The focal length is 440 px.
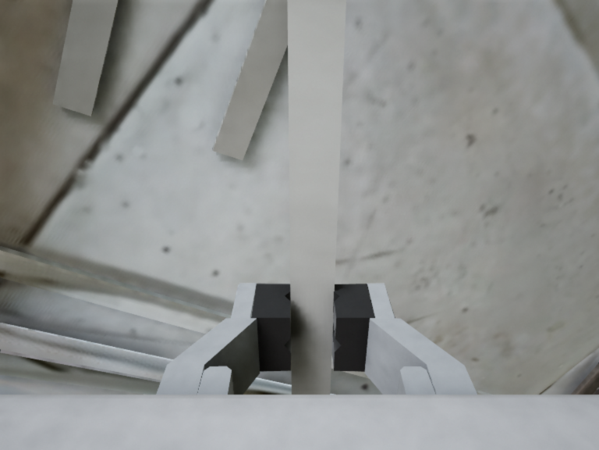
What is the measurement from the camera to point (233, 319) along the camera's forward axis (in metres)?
0.106

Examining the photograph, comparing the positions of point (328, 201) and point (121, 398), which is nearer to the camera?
point (121, 398)

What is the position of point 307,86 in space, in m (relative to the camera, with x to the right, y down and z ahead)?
(0.002, -0.030, 0.094)

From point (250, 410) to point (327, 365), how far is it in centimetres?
5.9

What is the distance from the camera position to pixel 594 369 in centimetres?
28.8

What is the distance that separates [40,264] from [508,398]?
16.1 centimetres

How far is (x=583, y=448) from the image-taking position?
0.215ft

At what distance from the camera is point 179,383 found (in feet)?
0.285

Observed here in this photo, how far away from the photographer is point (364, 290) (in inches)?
4.62

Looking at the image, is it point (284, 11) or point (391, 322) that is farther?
point (284, 11)

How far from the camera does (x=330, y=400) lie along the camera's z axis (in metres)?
0.075

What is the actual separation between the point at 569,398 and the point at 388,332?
0.122ft

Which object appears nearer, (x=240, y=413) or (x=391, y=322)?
(x=240, y=413)

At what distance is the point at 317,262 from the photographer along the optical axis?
0.371ft

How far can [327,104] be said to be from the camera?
0.096 meters

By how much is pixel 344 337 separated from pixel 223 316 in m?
0.100

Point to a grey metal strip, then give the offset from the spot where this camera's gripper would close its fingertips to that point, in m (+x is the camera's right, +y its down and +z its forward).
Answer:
(317,145), offset (0.001, -0.040, -0.028)

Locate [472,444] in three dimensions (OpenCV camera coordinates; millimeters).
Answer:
(26, 33, 66)
